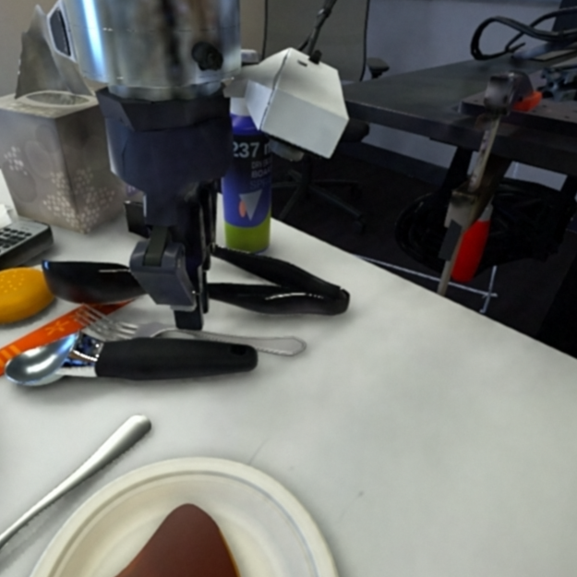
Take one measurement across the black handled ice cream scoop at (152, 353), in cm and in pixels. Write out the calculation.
Physical size ~ 18.5 cm
Opposite edges: (10, 359), (255, 349)
Size in pixels = sqrt((255 - 10)**2 + (359 - 349)**2) = 245 px
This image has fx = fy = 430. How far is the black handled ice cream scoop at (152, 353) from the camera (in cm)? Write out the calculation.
Distance from the camera = focal length * physical size / size in pixels = 430 * 18.5 / 245 = 32.5 cm
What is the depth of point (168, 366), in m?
0.313
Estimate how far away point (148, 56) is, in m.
0.203
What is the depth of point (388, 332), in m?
0.377
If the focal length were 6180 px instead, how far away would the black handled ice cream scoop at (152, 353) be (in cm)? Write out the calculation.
Distance from the camera = focal length * physical size / size in pixels = 6180 * 18.5 / 245 = 466.7 cm
